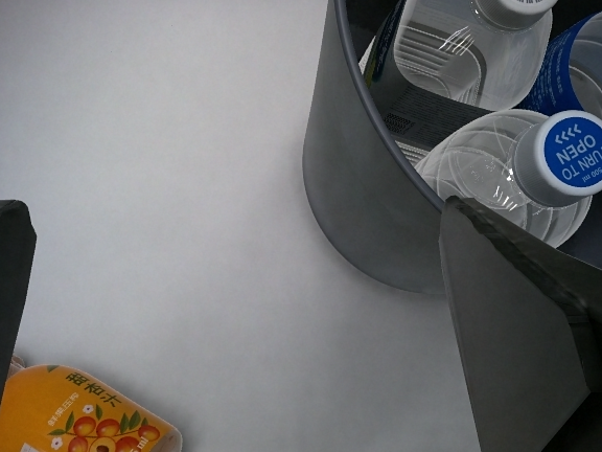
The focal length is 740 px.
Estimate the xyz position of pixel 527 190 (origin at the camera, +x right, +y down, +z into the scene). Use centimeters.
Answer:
(8.1, -1.2, 26.5)

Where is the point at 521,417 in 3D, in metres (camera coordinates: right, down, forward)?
(0.033, 0.028, 0.110)

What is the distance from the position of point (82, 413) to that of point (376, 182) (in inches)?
8.12

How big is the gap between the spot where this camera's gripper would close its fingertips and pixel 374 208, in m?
0.143

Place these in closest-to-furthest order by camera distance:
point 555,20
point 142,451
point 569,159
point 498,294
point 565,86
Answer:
point 498,294, point 569,159, point 565,86, point 142,451, point 555,20

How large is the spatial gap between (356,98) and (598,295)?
13.3 centimetres

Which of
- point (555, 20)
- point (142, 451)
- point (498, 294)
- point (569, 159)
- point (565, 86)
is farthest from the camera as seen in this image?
point (555, 20)

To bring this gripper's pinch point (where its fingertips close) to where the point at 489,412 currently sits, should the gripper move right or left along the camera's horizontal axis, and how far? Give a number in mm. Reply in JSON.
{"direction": "right", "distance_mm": 45}

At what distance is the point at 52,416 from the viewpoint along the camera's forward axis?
1.190 ft

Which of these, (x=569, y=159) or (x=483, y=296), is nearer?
(x=483, y=296)

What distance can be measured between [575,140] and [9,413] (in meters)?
0.288

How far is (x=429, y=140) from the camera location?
1.249ft

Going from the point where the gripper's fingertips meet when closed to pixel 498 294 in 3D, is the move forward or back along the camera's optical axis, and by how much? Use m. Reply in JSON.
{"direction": "back", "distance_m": 0.027}

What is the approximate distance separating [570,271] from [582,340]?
1.8 cm

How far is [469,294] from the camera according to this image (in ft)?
0.436

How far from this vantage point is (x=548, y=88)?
317 millimetres

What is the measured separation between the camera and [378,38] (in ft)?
1.234

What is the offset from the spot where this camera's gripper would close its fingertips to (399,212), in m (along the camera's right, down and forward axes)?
(0.046, 0.002, 0.108)

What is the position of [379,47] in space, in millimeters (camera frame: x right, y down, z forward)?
(38, -87, 362)

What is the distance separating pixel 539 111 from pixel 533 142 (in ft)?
0.268

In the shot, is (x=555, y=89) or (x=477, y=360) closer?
(x=477, y=360)

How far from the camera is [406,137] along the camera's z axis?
0.386m

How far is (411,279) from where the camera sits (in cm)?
36.7

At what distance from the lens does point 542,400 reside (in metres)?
0.100

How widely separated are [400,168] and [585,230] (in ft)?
0.737

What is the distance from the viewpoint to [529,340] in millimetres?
103
